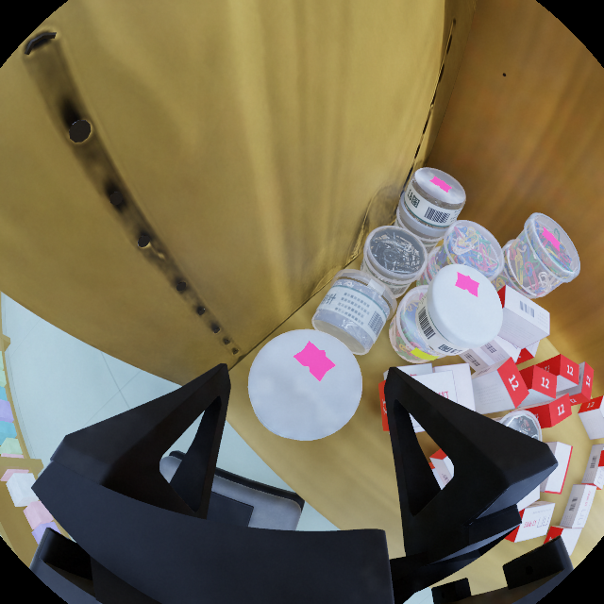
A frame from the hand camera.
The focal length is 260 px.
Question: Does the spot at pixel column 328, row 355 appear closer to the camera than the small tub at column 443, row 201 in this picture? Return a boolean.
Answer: True

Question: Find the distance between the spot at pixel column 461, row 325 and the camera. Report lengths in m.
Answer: Somewhere near 0.137 m.

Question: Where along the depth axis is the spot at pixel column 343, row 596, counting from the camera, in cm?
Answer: It's roughly 1.9 cm from the lens.

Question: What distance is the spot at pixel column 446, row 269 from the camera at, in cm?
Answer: The spot at pixel column 446, row 269 sits about 15.4 cm away.

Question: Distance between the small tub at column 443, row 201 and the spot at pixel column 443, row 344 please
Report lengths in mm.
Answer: About 112 mm, straight-line.

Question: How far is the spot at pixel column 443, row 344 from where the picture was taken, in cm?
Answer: Around 15.4 cm.

